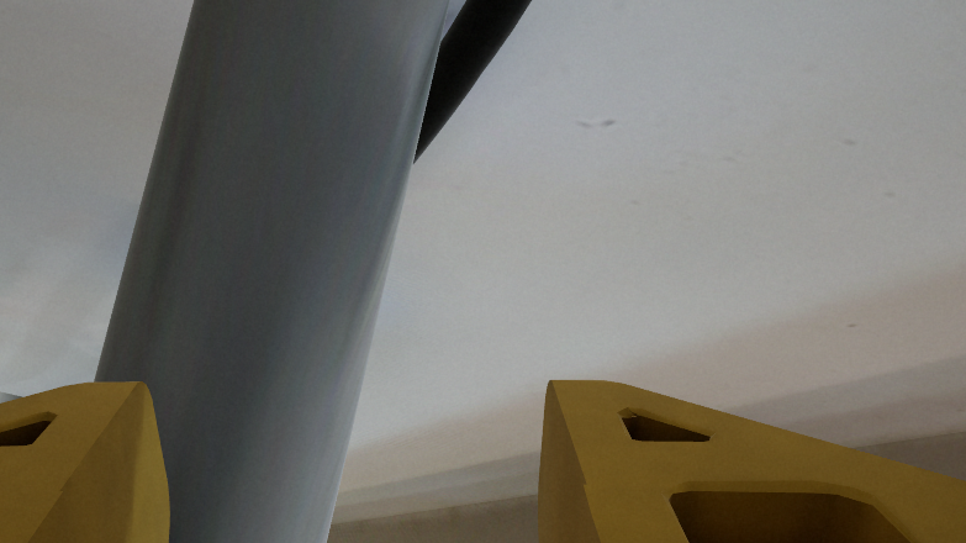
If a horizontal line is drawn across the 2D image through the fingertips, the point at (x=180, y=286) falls above it.
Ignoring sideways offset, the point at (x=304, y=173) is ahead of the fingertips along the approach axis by 2.8 centimetres.
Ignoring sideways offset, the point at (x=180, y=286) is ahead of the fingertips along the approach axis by 2.1 centimetres.
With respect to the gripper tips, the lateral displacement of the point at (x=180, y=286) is 1.6 centimetres to the left.
